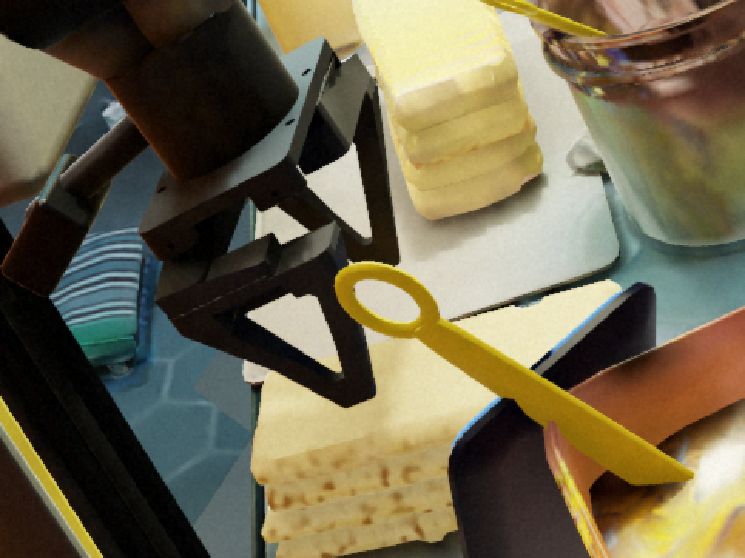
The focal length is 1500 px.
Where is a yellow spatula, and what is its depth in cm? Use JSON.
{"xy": [531, 390], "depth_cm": 39.8}
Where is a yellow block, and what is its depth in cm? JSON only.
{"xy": [440, 139], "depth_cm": 75.9}
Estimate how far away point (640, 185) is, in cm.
69.3
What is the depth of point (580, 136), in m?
0.778
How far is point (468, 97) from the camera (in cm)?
74.9
